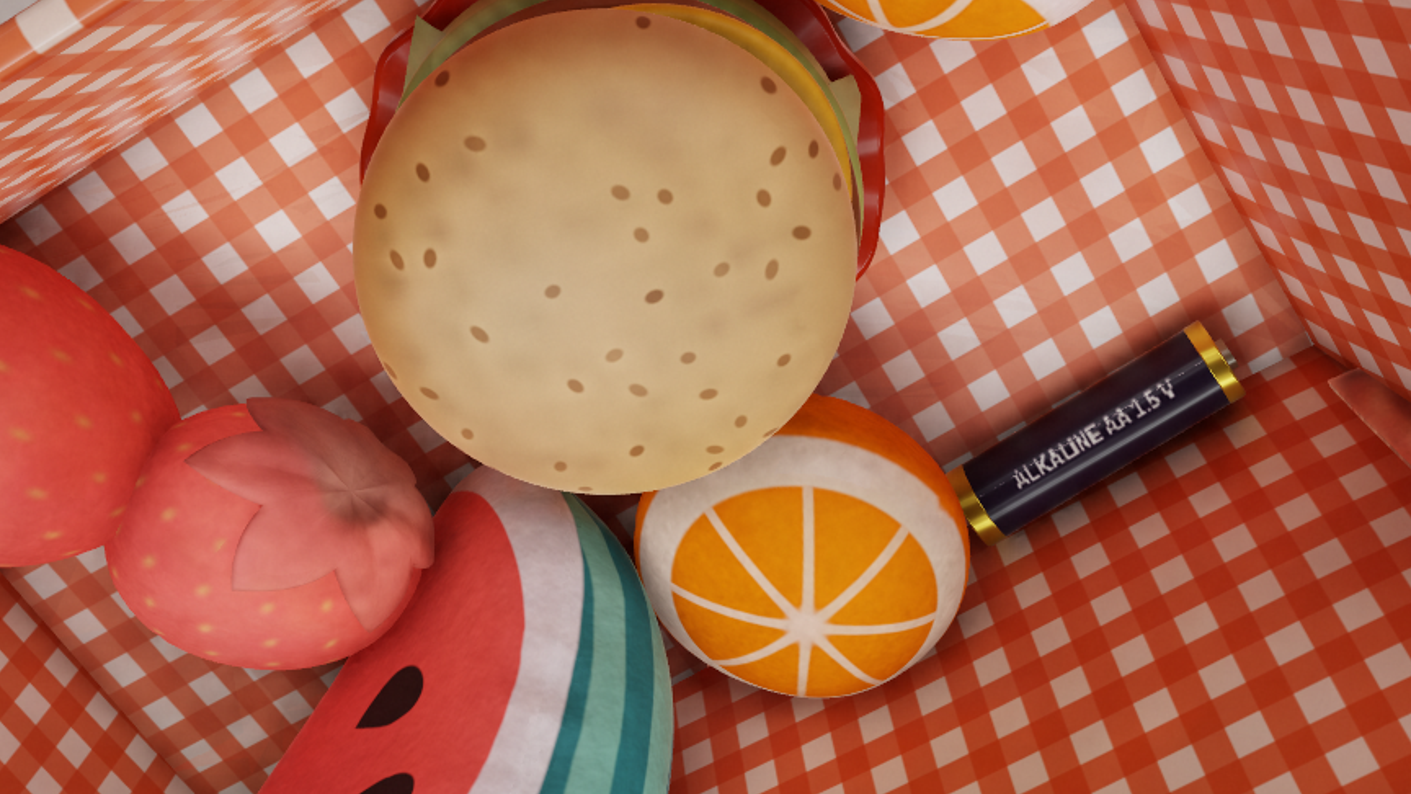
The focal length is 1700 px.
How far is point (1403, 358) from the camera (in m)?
0.254
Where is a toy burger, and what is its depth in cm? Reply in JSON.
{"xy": [588, 151], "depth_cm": 20.4}
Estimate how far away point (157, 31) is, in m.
0.185
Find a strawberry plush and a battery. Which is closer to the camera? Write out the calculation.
Strawberry plush: at (289, 533), depth ≈ 24.5 cm
Battery: at (1080, 456), depth ≈ 27.8 cm
Compare the depths: 24.5 < 27.8
Closer: strawberry plush
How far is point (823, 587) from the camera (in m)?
0.255
